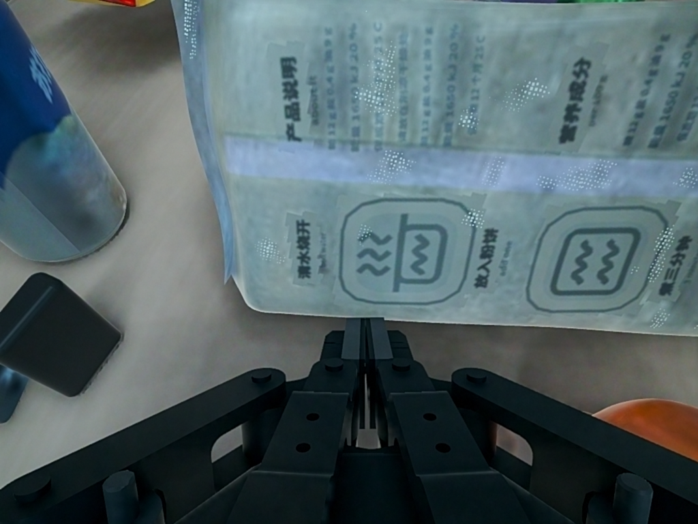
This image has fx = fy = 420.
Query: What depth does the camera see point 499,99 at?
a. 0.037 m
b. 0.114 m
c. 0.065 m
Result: b
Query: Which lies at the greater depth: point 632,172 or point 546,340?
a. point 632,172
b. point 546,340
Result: b
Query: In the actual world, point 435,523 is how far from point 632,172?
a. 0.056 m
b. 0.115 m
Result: b
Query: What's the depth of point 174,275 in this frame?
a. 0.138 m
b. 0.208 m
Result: b
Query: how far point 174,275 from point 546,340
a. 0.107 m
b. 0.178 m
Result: b
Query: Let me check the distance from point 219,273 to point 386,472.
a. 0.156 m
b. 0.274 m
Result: a
